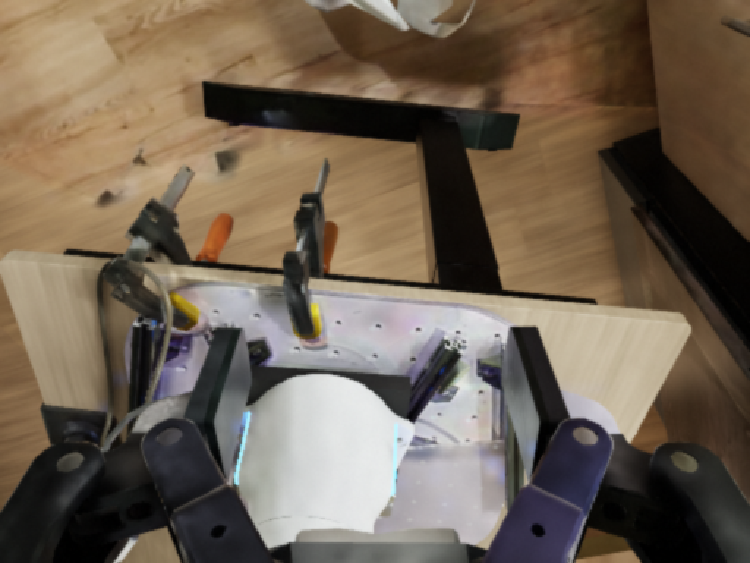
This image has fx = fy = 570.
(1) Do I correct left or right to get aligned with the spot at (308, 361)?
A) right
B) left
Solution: B
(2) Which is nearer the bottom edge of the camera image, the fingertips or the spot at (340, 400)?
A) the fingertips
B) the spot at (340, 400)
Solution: B
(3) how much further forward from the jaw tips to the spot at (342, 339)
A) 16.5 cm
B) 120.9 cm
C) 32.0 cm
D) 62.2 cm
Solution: C
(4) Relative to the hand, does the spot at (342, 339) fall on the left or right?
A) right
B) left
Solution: B
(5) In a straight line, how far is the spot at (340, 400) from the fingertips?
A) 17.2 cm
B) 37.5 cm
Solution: B
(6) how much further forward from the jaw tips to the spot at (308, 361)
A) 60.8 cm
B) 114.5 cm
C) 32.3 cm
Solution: C
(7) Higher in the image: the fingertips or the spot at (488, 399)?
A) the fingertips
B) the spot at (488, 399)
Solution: A
